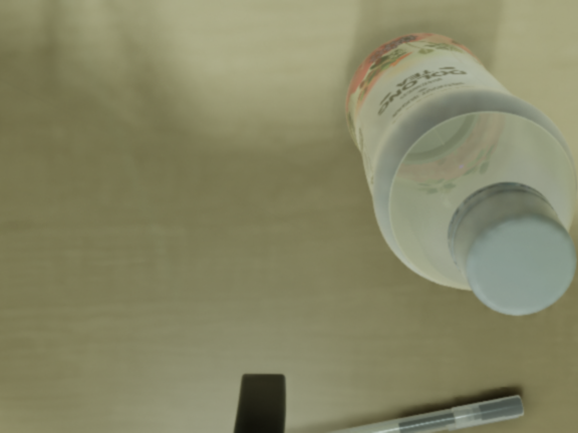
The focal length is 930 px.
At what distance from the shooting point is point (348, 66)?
432 mm

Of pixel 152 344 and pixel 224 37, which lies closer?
pixel 224 37

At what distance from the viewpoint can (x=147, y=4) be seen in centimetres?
42.2

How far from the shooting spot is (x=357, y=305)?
474 mm

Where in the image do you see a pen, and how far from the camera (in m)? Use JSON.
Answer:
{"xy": [478, 415], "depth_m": 0.484}

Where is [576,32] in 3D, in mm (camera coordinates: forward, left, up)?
(428, -134, 86)

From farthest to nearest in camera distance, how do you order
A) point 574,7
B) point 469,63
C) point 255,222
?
1. point 255,222
2. point 574,7
3. point 469,63

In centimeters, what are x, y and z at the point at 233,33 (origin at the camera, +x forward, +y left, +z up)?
(42.7, 2.6, 8.4)

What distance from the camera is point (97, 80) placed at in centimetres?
43.3

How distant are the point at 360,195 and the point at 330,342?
0.266ft

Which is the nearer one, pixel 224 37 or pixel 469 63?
pixel 469 63

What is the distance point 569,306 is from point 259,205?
0.554 feet

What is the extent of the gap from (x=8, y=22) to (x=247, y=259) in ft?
0.52

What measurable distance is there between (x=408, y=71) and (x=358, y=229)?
124 mm

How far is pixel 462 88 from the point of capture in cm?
29.9

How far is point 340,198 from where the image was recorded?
0.45 metres

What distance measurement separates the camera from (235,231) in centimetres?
45.9

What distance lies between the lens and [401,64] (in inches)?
14.53
